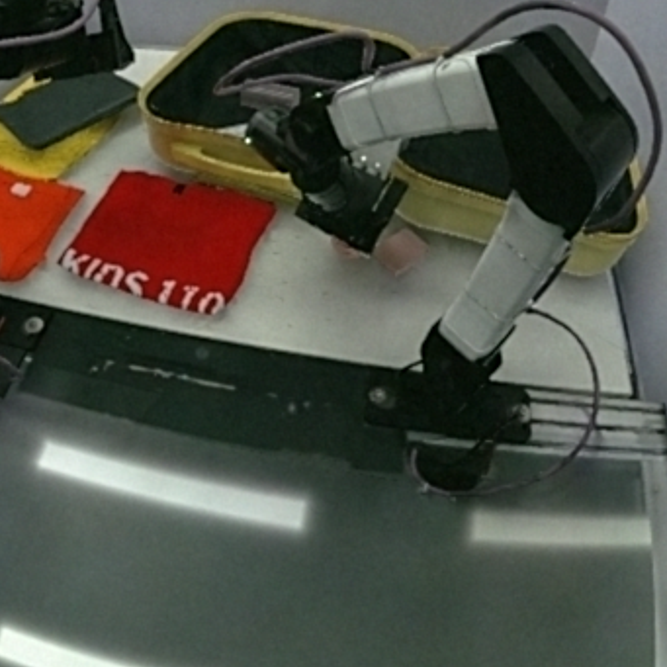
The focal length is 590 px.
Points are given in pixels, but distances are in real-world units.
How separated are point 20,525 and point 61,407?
15.0 centimetres

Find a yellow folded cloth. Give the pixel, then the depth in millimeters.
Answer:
[4, 153], 868 millimeters

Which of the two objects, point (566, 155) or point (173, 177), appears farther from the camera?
point (173, 177)

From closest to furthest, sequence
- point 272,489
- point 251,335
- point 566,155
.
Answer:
point 566,155 < point 272,489 < point 251,335

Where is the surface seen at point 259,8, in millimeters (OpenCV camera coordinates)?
(-145, -663, 1069)

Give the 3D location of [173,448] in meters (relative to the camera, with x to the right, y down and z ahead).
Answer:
(-0.173, 0.130, 0.625)

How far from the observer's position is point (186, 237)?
792 millimetres

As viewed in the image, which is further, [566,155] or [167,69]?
[167,69]

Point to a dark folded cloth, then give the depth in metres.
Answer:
[67, 114], 0.903 metres

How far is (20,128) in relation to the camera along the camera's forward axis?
0.878m

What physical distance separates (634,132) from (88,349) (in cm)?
63.0

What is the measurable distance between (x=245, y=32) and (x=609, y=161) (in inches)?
35.48

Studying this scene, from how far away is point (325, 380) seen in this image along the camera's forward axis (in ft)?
2.284

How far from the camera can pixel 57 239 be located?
2.583 ft

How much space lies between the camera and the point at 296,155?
54.5 cm

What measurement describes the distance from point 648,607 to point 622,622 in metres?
0.038

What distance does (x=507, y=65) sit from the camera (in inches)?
12.83

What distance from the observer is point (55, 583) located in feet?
1.701

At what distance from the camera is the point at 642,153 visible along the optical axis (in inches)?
33.20
